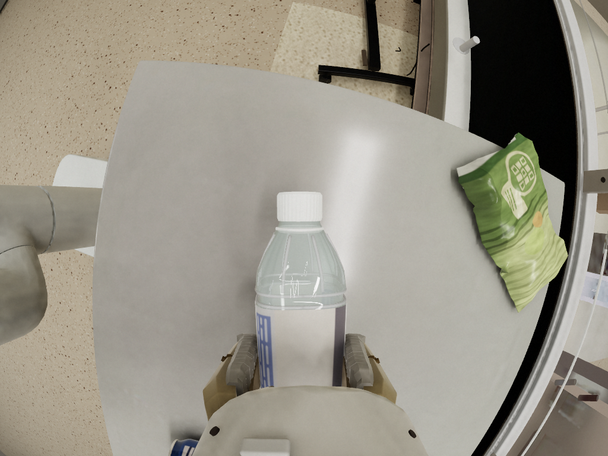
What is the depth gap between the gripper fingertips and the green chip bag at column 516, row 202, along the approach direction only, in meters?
0.04 meters
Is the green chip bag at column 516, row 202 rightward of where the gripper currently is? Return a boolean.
true
